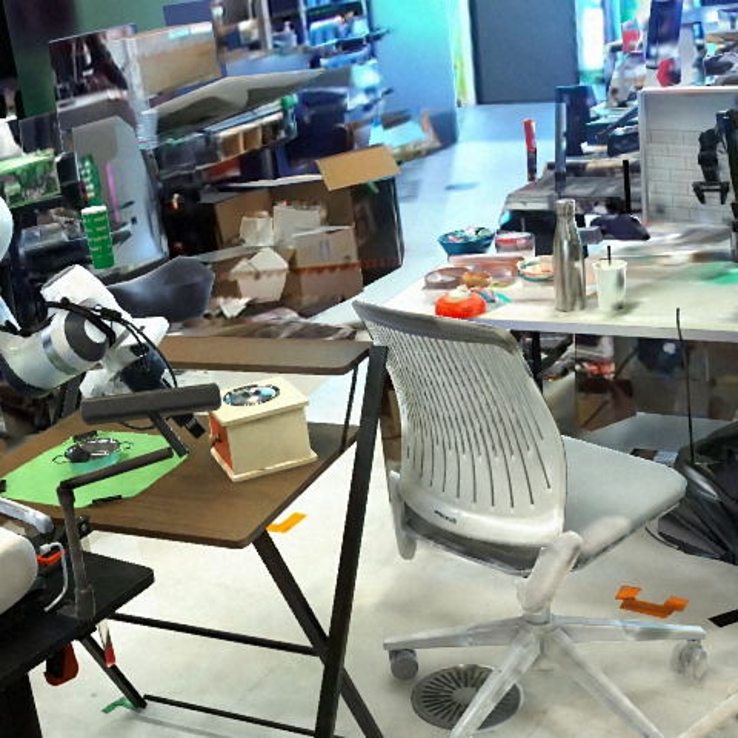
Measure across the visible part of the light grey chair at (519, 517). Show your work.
True span ≈ 53.5 cm
Endpoints: (395, 529), (679, 503)
Span in pixels = √((679 − 395)² + (529 − 503)²) = 285 px
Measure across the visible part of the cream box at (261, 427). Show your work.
True span ≈ 16.8 cm
Endpoints: (209, 441), (305, 417)
Span in pixels = √((305 − 209)² + (441 − 417)²) = 99 px
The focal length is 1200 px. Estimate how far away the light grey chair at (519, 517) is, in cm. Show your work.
Distance from the camera = focal length × true span / span in pixels = 1200 × 53.5 / 285 = 225.3 cm
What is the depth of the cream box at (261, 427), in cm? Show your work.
Distance from the camera = focal length × true span / span in pixels = 1200 × 16.8 / 99 = 203.6 cm
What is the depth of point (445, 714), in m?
2.453
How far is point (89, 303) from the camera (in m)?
1.831
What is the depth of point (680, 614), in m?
2.650
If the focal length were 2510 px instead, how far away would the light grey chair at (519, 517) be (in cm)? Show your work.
Distance from the camera = focal length × true span / span in pixels = 2510 × 53.5 / 285 = 471.2 cm
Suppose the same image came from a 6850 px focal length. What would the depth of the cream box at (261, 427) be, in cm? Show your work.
Distance from the camera = focal length × true span / span in pixels = 6850 × 16.8 / 99 = 1162.4 cm
